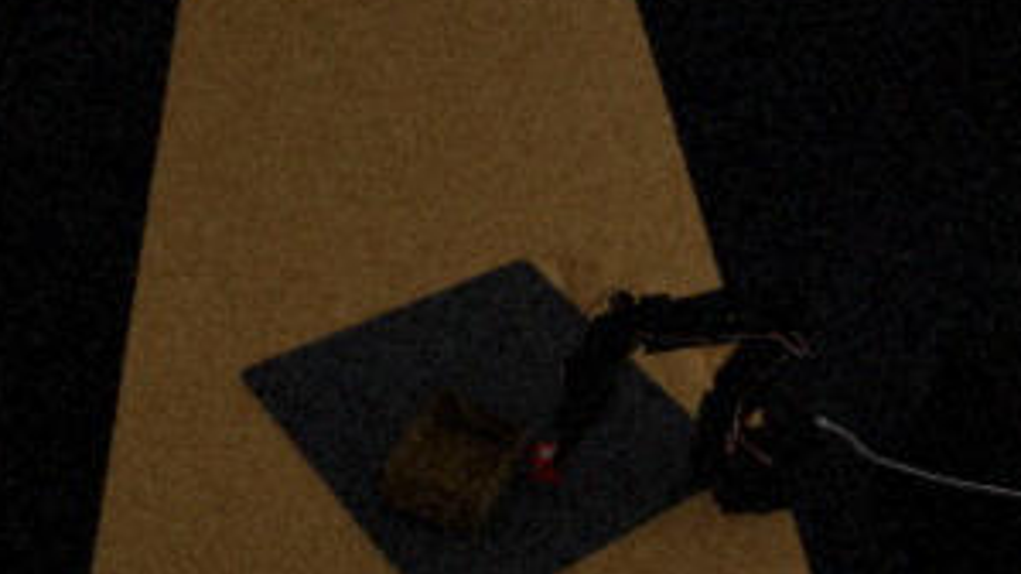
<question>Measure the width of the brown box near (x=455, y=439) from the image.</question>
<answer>Measured across, the brown box near (x=455, y=439) comes to 0.11 m.</answer>
